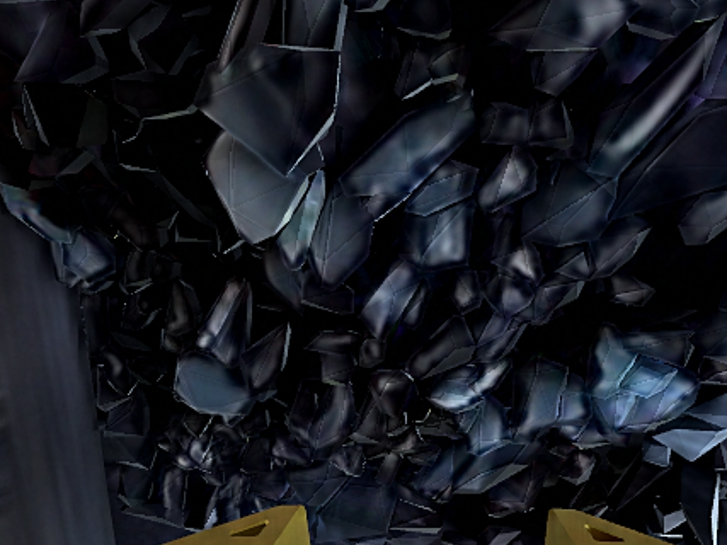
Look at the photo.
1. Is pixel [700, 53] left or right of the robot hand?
Right, I think.
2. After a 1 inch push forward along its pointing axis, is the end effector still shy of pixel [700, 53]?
Yes
